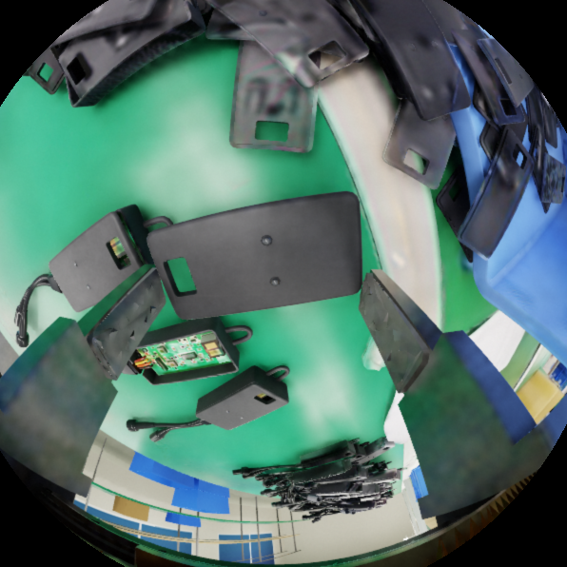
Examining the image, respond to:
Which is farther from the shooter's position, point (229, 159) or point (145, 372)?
point (145, 372)

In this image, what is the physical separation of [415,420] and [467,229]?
90 mm

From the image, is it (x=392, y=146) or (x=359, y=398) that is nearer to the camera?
(x=392, y=146)

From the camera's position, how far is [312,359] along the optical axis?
0.14 meters

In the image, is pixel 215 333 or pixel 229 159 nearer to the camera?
pixel 229 159

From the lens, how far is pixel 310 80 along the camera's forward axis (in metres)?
0.06

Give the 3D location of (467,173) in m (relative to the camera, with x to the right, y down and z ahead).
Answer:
(0.096, -0.055, 0.078)

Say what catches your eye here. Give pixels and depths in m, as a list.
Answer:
- black housing cover (257, 241): 0.064 m

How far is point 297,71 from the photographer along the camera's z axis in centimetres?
5.9

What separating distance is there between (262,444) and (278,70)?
311mm

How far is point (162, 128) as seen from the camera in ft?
0.24

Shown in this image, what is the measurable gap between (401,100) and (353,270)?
8.6 cm

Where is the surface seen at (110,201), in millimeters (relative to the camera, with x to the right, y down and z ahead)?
(-86, -41, 83)

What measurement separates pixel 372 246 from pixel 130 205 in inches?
4.75

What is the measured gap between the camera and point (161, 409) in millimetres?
164

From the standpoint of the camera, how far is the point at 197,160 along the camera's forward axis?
0.08 metres

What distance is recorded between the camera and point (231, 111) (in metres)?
0.07

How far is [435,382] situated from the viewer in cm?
3.6
